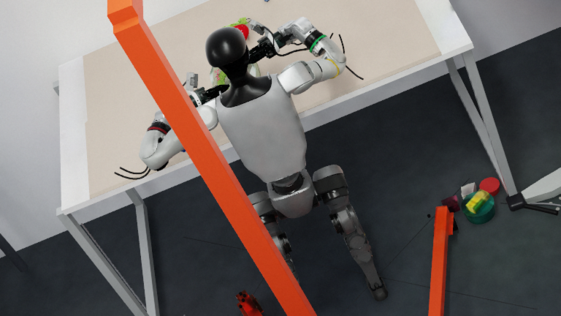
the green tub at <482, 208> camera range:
3.72 m
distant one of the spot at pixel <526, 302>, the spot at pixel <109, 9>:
the spot at pixel <526, 302>
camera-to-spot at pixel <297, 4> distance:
3.67 m
